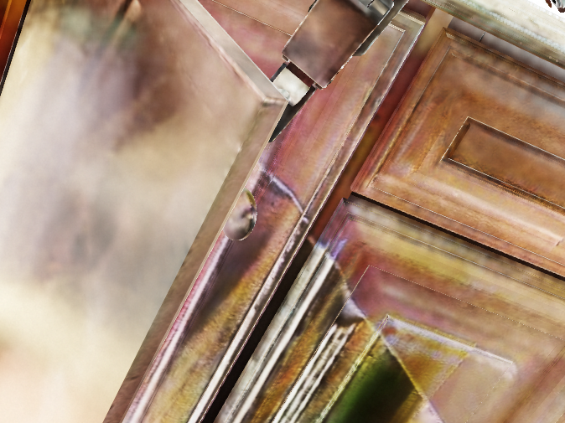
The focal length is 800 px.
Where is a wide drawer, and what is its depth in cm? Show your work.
Position in the image: (514, 134)
Edges: (488, 246), (556, 78)
Apparent size = √((556 - 488)² + (246 - 78)²) = 181 px
Physical size ≈ 15.9 cm
Distance = focal length × physical size / apparent size = 800 × 15.9 / 181 = 70.3 cm
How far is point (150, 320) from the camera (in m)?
0.43
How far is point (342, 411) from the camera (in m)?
0.81
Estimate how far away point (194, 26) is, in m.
0.41
